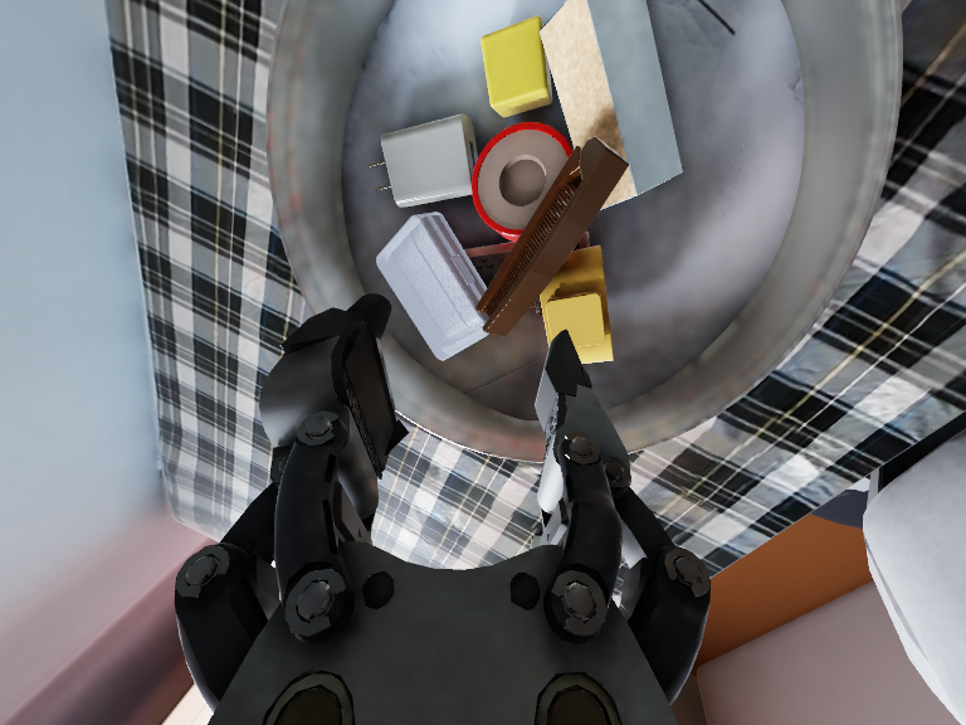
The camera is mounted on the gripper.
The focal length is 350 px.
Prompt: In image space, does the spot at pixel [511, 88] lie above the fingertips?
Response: Yes.

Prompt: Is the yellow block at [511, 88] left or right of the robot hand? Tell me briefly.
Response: Easy: right.

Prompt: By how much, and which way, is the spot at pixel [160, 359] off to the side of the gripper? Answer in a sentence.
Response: It's 0.329 meters to the left.

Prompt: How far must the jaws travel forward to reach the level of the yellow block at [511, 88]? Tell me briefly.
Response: 0.105 meters or so.

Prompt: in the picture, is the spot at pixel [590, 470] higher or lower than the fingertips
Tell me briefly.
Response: In the picture, the spot at pixel [590, 470] appears lower than the fingertips.

